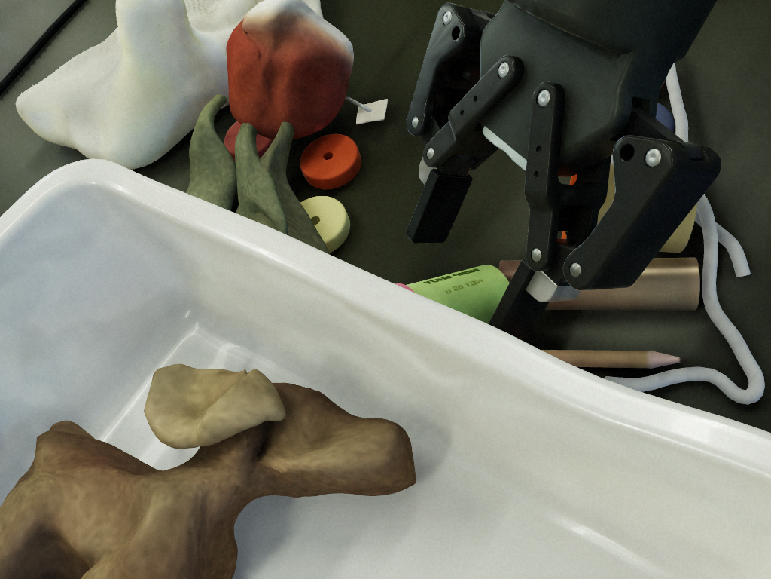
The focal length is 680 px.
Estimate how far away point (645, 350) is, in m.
0.311
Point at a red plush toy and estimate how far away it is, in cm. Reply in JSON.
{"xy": [303, 84], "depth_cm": 38.4}
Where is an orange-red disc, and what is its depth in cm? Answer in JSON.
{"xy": [317, 163], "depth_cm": 41.2}
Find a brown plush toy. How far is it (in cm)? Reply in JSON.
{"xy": [140, 510], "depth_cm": 26.8}
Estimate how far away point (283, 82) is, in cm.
38.0
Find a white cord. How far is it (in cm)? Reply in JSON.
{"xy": [707, 215], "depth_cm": 32.5}
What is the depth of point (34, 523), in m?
0.278
